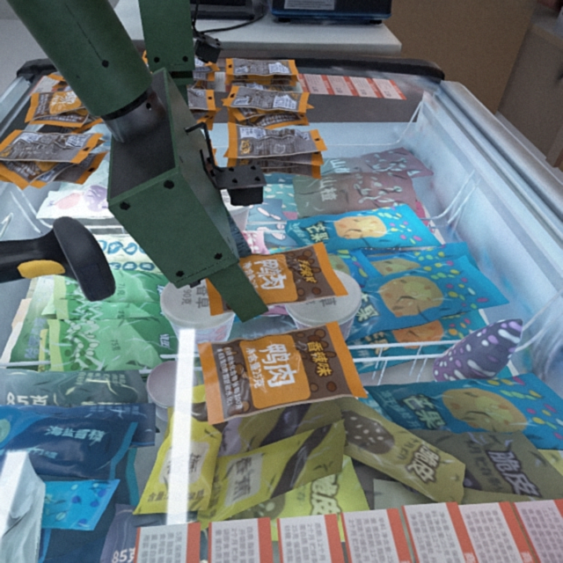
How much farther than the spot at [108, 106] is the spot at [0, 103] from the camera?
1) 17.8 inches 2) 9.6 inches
1
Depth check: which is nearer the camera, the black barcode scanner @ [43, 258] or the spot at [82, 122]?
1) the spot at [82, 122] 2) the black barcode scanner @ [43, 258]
2
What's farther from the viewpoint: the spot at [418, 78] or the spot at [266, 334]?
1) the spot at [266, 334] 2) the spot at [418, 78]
2
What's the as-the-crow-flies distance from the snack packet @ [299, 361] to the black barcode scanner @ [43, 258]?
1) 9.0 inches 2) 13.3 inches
1
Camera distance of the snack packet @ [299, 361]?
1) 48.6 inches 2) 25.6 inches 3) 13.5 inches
3
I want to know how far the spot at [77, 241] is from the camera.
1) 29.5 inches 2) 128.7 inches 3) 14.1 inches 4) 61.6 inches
3
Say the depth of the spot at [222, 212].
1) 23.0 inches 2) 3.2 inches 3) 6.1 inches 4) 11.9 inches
4
